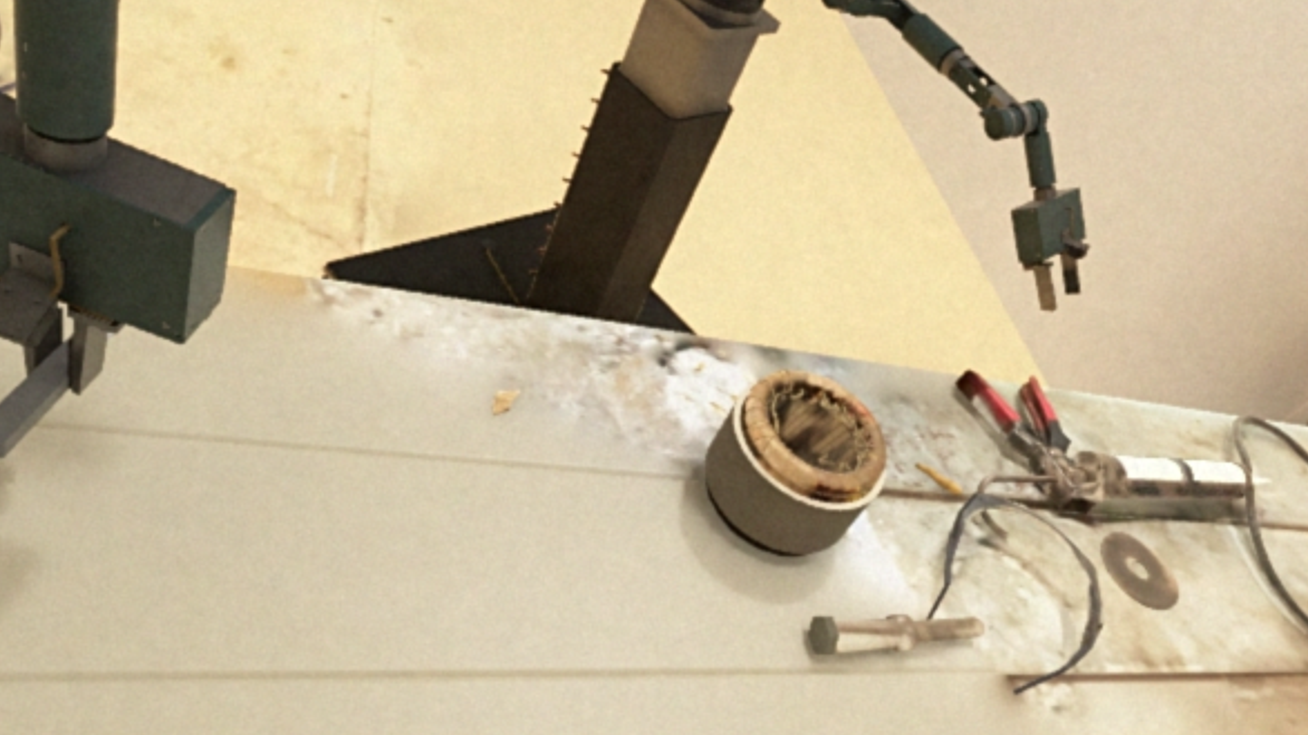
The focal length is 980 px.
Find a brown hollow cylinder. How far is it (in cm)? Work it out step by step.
Position in the image: (746, 481)
Endpoints: (744, 540), (845, 389)
Span in the image = sqrt((845 - 744)^2 + (540 - 389)^2) = 182 px
Real span: about 15.7 cm
Distance from the camera = focal length * real span / span in the image = 980 * 15.7 / 182 = 84.5 cm
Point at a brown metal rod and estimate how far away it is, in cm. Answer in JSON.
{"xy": [896, 633], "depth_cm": 79.1}
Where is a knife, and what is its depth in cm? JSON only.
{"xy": [7, 432], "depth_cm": 53.6}
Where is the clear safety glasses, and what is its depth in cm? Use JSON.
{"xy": [1081, 588], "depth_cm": 91.9}
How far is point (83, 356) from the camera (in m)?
0.56
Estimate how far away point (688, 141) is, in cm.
138.0
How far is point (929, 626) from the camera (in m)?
0.81
